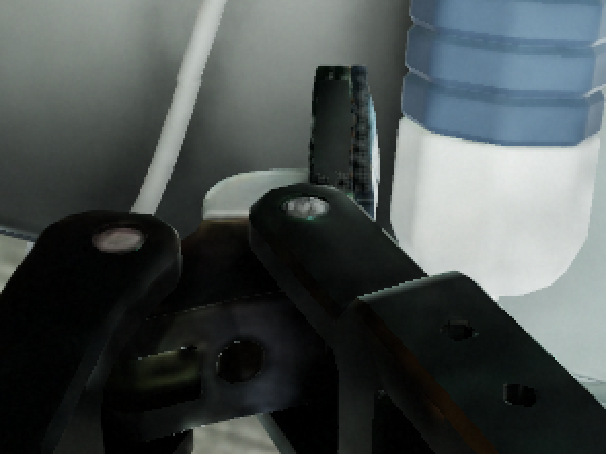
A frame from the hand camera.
1. For this image, determine the depth of the hand controller @ [533, 120].
7.1 inches
2. Between the point at [352, 11] and the point at [253, 354], what's closest to the camera?
the point at [253, 354]
3. how far away is the point at [118, 214] from the camera in this shot
4.7 inches
4. Tell me if the point at [559, 60] is beyond 4 inches from the camera.
yes
5. I'd like the distance from the camera to the point at [374, 62].
8.2 inches
6. Find the depth of the point at [547, 87].
7.1 inches
7. I want to know how far the point at [95, 132] is from the camera.
7.7 inches
8. Tell me the distance between the point at [547, 87] and the hand controller @ [533, 120].
0.2 inches
